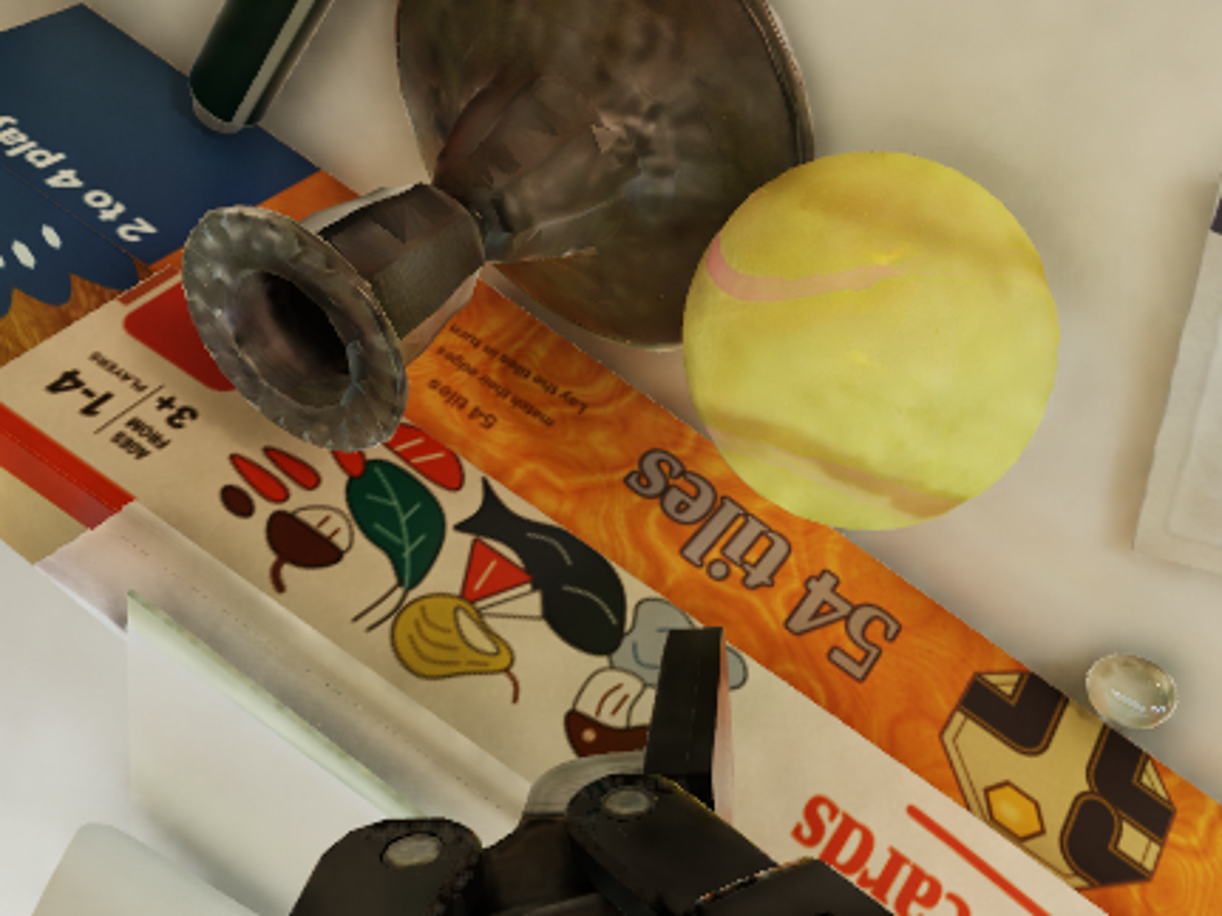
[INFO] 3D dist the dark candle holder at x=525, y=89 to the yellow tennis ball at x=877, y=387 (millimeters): 91
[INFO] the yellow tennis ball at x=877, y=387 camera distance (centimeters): 19
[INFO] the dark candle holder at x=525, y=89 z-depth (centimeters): 23
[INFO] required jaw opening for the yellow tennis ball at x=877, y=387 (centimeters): 6
